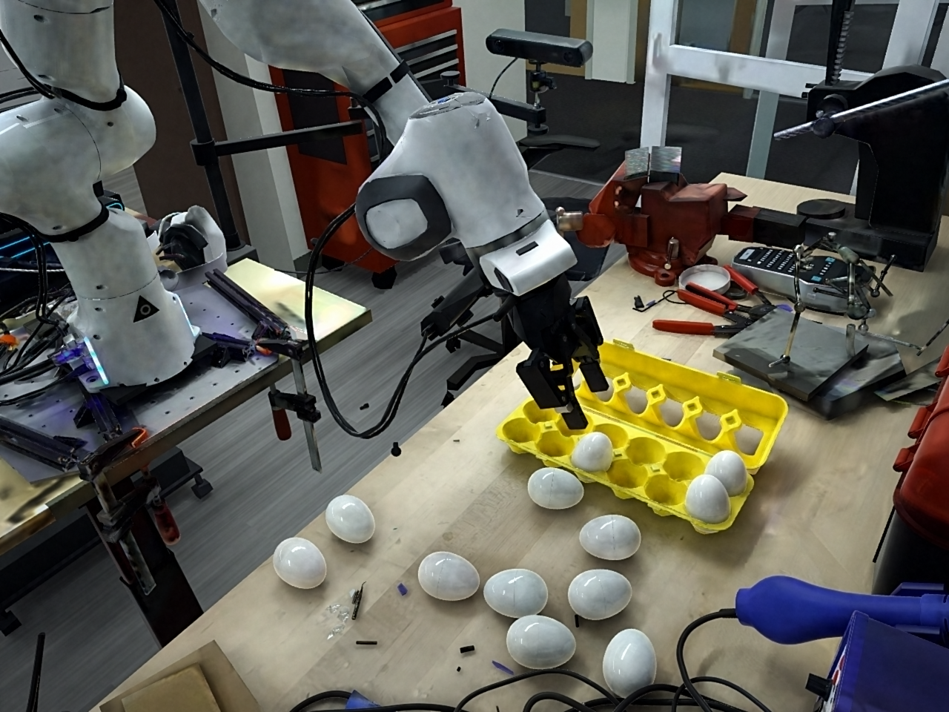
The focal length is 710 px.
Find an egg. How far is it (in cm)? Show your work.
Pixel: (584, 455)
Opposite edges: (572, 452), (613, 452)
Apparent span = 613 - 572 = 41 px
Actual span: about 4.6 cm
Depth = focal length * actual span / apparent span = 710 * 4.6 / 41 = 79.7 cm
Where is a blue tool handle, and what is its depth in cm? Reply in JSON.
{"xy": [784, 598], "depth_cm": 59.8}
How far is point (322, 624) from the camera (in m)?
0.700
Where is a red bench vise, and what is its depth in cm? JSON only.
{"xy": [665, 241], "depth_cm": 120.9}
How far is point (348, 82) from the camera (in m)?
0.744
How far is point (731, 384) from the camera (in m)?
0.857
